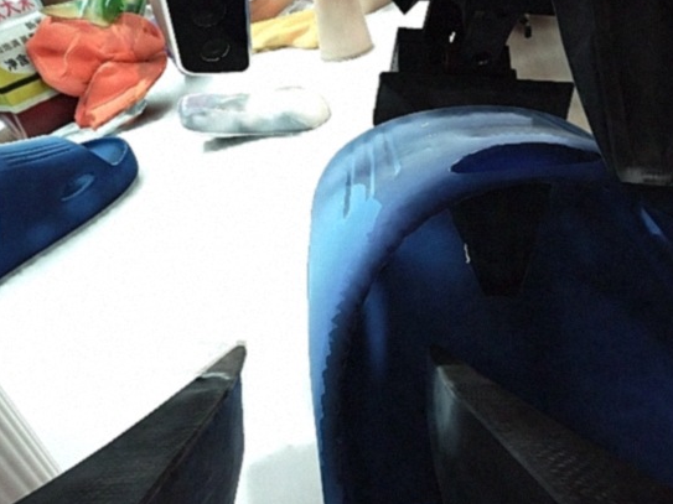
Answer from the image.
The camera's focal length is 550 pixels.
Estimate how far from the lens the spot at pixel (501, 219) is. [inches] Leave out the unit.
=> 5.9
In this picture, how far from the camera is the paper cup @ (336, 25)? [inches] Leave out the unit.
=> 27.0
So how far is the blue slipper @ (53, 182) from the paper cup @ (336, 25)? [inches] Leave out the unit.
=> 15.6
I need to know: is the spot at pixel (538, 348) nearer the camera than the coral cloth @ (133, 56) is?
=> yes
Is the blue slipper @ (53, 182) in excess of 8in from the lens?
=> yes
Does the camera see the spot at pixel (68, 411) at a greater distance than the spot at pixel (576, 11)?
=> yes
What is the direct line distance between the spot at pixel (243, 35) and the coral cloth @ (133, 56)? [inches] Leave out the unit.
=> 24.1
